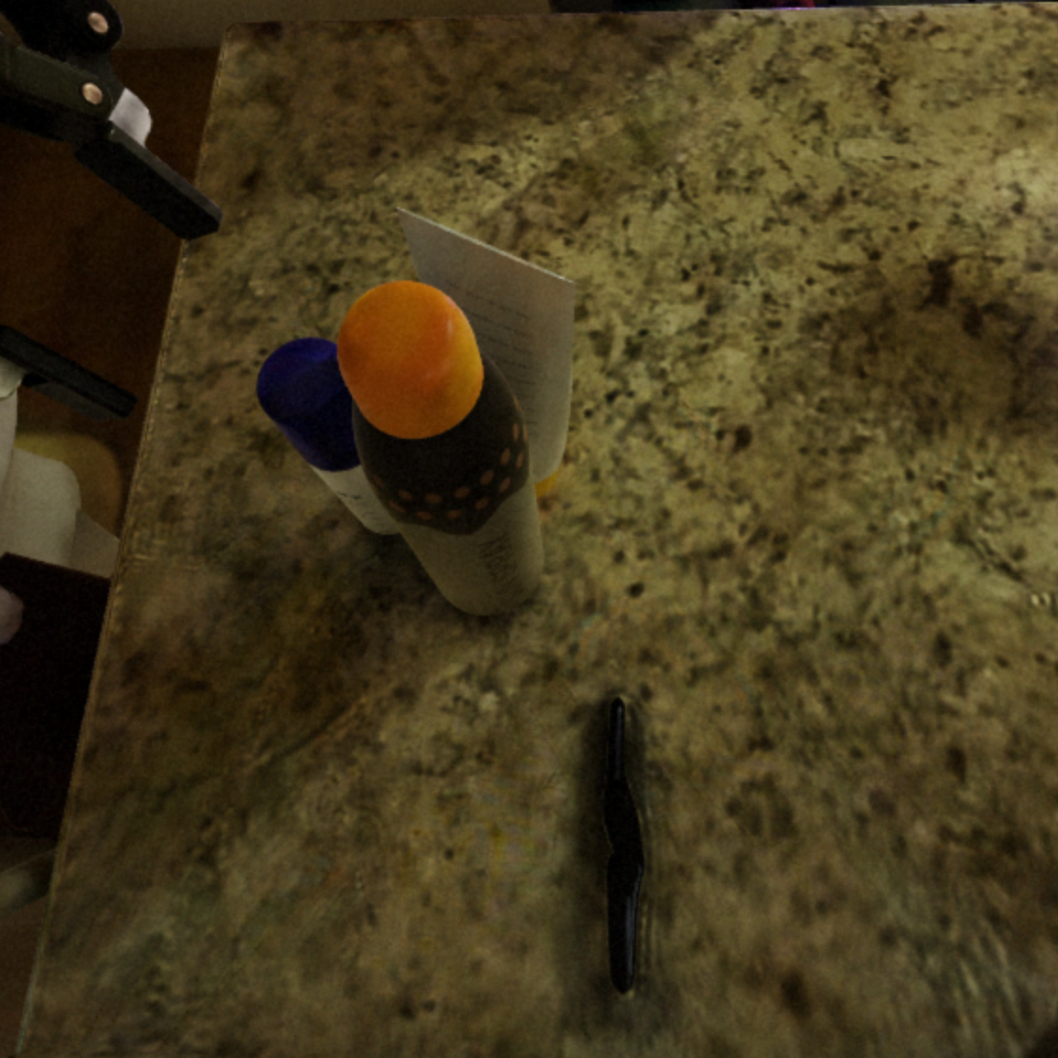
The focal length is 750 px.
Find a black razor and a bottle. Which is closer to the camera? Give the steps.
Black razor: at (622, 863), depth ≈ 30.1 cm
Bottle: at (437, 401), depth ≈ 17.5 cm
Comparison: 17.5 < 30.1
Answer: bottle
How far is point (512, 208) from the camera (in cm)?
41.2
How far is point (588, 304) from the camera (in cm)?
39.2
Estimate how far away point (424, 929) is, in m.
0.31
